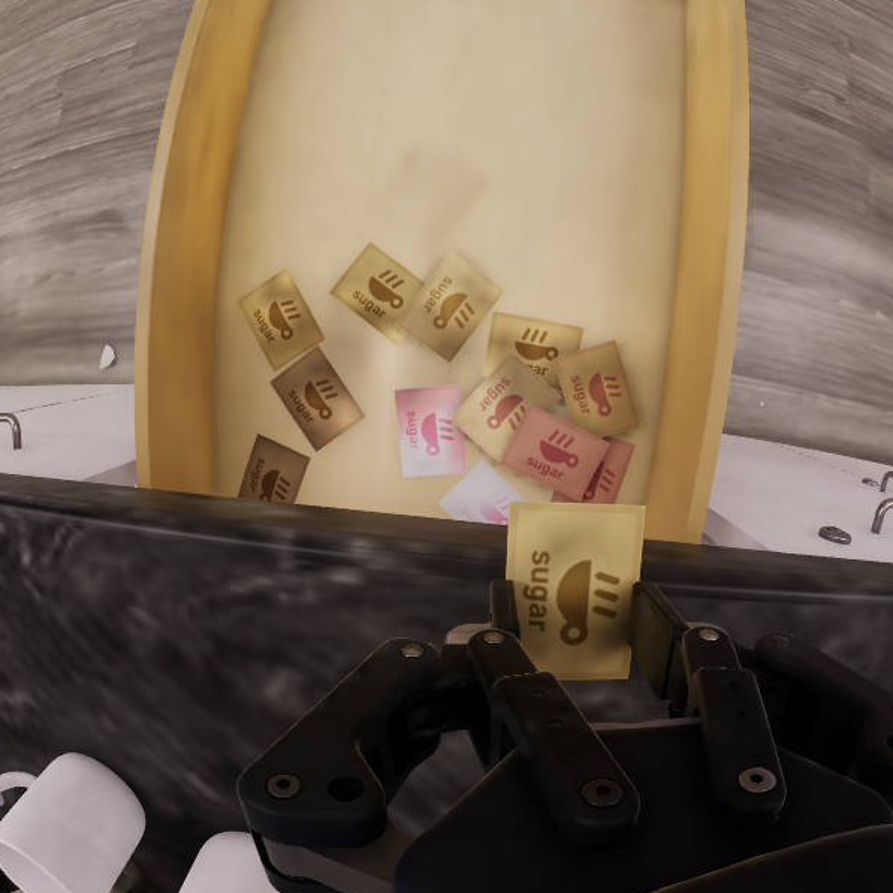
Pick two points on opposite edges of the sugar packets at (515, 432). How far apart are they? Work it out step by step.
Physical size ≈ 15.9 cm
Edges: (399, 446), (638, 418)
Size in pixels = sqrt((638 - 399)^2 + (446 - 418)^2) = 241 px
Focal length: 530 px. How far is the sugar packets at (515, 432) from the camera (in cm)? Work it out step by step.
Depth = focal length * physical size / size in pixels = 530 * 15.9 / 241 = 35.0 cm
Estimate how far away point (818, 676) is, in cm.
10.1
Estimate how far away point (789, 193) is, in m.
0.882
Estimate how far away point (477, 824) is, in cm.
7.0
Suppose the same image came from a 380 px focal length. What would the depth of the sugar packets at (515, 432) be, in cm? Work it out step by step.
Depth = focal length * physical size / size in pixels = 380 * 15.9 / 241 = 25.1 cm
